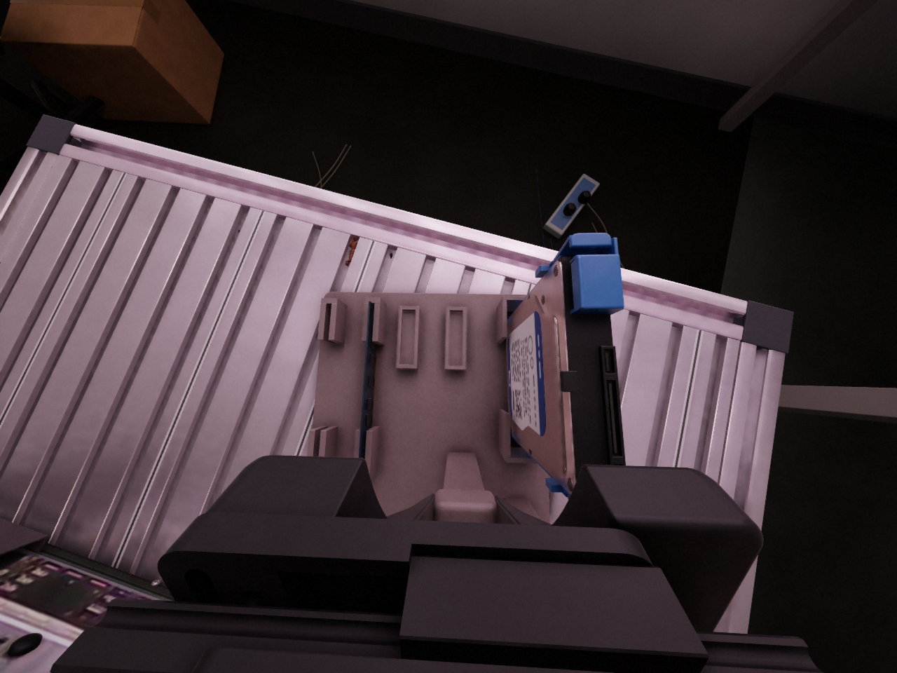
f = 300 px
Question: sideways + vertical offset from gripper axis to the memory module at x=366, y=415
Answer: left by 79mm, then down by 22mm

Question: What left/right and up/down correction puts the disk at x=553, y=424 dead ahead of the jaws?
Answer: right by 41mm, then up by 42mm

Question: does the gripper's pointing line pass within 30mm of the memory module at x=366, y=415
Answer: no

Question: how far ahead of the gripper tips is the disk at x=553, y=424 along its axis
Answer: ~8mm

